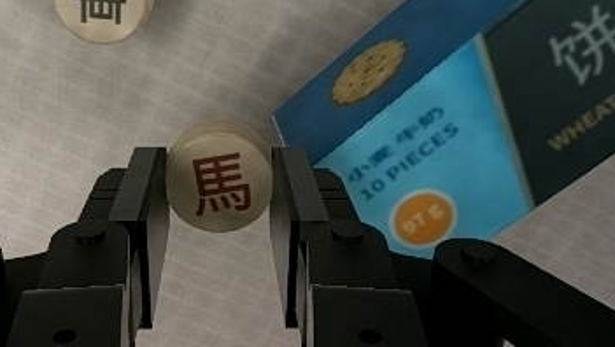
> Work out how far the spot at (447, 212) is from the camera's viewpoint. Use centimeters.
Approximately 17.5 centimeters
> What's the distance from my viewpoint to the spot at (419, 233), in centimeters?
Approximately 17.7 centimeters
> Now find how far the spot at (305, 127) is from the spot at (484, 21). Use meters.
Approximately 0.055 meters
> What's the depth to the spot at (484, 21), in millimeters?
Approximately 157 millimeters
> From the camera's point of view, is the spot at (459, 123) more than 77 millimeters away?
Yes
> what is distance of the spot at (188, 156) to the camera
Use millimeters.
Approximately 131 millimeters
